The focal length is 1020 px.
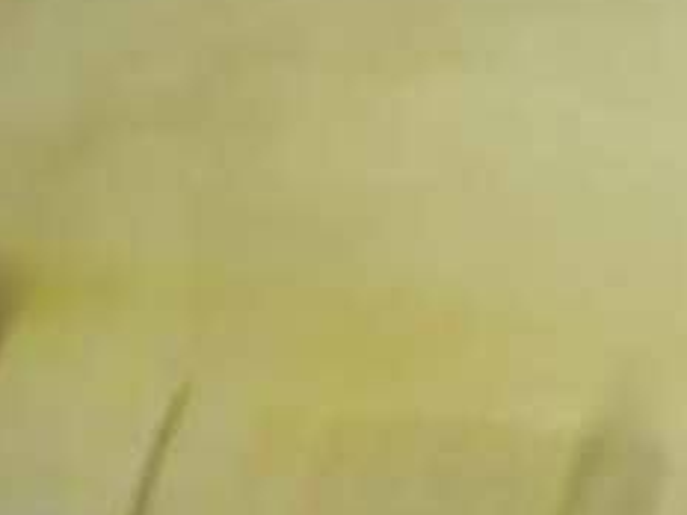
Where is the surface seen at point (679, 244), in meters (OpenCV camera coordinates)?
(0.164, -0.007, 0.488)

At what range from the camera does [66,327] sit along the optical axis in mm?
665

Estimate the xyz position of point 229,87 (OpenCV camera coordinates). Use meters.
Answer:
(-0.074, -0.112, 0.671)

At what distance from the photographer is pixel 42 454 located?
634 mm

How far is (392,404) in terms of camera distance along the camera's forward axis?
21.04 inches

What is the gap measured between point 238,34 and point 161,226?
140mm

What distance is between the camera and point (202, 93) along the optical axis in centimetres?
68.0

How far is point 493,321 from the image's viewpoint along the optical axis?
52.3 centimetres

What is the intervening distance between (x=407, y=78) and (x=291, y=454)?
229 millimetres

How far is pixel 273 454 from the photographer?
559mm

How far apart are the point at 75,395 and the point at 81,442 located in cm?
3.2

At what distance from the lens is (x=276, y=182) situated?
0.625m

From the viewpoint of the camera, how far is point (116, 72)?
0.729 meters

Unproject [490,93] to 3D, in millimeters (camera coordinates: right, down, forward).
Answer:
(84, -94, 574)

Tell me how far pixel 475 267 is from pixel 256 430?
5.97 inches

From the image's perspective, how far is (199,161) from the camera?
26.04 inches

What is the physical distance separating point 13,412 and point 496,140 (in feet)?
1.141

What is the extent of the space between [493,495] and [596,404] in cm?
6.7
